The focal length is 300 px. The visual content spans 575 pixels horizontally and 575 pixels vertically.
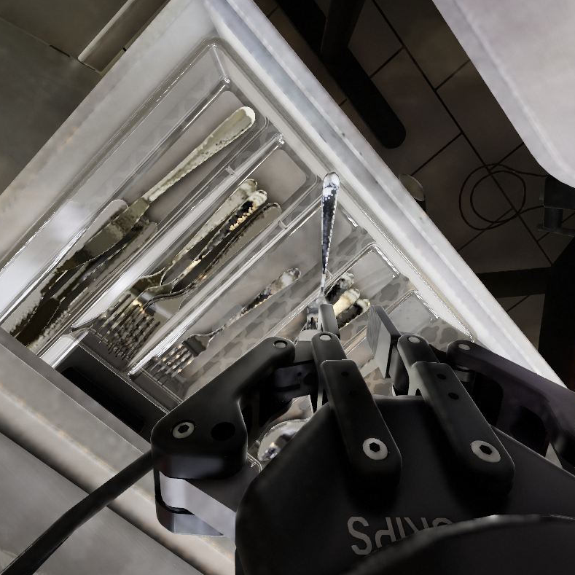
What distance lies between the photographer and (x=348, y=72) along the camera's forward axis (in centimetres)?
76.8

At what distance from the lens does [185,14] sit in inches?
6.62

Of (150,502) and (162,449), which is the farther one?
(150,502)

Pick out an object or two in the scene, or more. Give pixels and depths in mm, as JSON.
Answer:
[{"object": "dinner fork", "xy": [221, 212], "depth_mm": 272}, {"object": "silver fork", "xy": [331, 191], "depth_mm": 227}, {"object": "silver knife", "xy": [95, 243], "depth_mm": 280}, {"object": "table knife", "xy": [25, 313], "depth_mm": 307}]

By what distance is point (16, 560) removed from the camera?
0.258 feet

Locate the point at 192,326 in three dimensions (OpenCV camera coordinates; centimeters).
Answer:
(-9.3, 3.6, 31.5)

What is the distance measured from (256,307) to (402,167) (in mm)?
801

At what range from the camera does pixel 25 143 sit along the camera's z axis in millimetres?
357

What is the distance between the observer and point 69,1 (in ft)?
2.008

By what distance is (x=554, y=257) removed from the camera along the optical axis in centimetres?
96.6

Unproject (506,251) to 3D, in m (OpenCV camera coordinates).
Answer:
(0.745, -0.128, 0.964)

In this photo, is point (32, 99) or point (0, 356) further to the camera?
point (32, 99)

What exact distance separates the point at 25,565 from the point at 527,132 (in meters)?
0.354

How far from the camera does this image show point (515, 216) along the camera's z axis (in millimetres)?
912

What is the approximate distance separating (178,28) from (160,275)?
0.628 ft

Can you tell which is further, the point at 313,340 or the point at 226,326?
the point at 226,326

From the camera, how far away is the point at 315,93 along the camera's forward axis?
168mm

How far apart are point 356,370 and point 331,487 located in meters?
0.035
